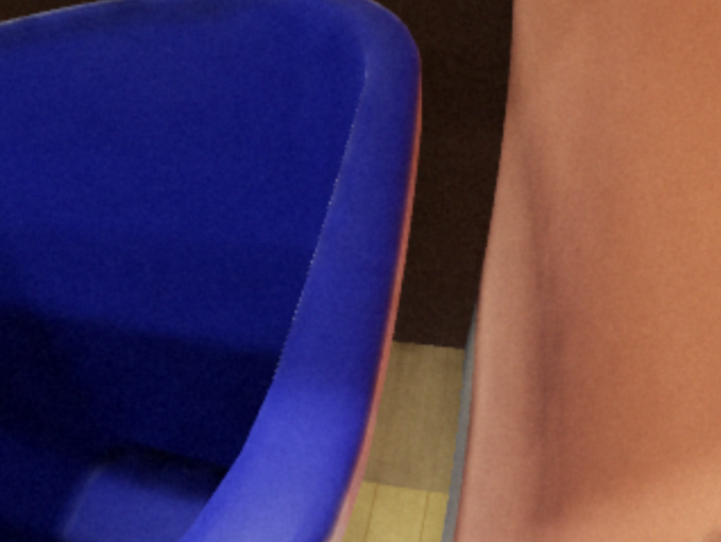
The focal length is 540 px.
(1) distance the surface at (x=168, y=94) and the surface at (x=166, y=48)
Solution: ~1 inch
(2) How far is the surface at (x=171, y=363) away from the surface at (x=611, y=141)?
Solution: Best guess: 14 inches.
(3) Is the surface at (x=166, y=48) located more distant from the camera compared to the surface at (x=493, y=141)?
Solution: no
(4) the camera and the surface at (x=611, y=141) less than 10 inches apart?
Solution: yes
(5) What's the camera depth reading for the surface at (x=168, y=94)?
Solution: Approximately 9 inches.
